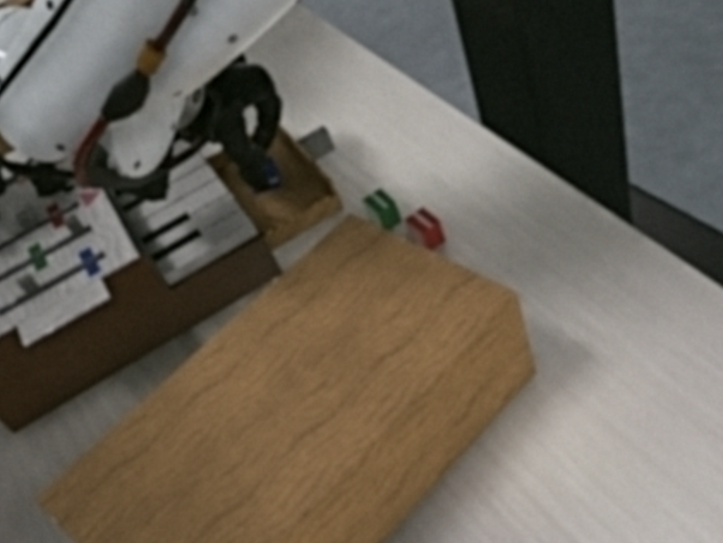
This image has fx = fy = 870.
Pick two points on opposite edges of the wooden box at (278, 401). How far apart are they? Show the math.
True size ≈ 16.6 cm
Opposite edges: (213, 336), (400, 524)
Size in the image = √((400 − 213)² + (524 − 336)²) = 265 px
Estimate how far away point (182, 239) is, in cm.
66.1
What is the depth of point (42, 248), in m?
0.644
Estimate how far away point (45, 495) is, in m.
0.501
